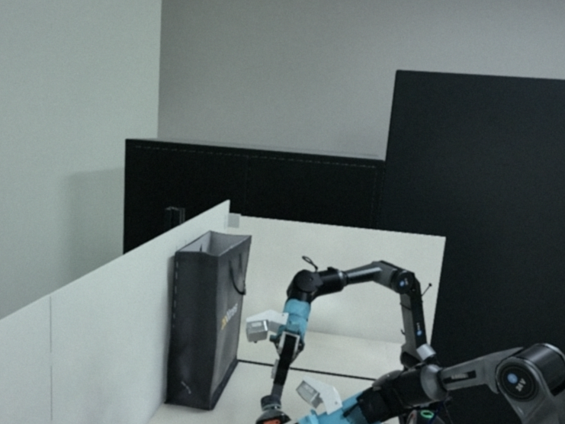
> At what distance from the camera does the dark grey bag near 190,376 appear?
[1] 238 centimetres
[2] 125 centimetres
[2] 125 centimetres
> How far off is point 467,257 from the dark grey bag near 190,376?
[1] 268 centimetres
[2] 85 centimetres
[3] 48 centimetres
[4] 151 centimetres
[4] 151 centimetres
> Which has the lower depth value, point 280,240 or point 492,383?
[1] point 280,240
[2] point 492,383
[2] point 492,383
> whats closer to the camera point 277,259 or point 547,116
[1] point 277,259
[2] point 547,116
[1] point 277,259
> Does point 356,303 lie beyond 100 centimetres of the camera?
[1] Yes
[2] No
[1] Yes
> How far do you reckon point 280,240 is from point 356,303?
[1] 17 centimetres
[2] 25 centimetres
[3] 34 centimetres
[3] 34 centimetres
> camera to point 467,257 distance pls
[1] 54 centimetres
[2] 230 centimetres
[3] 142 centimetres
[4] 87 centimetres
[2] 230 centimetres
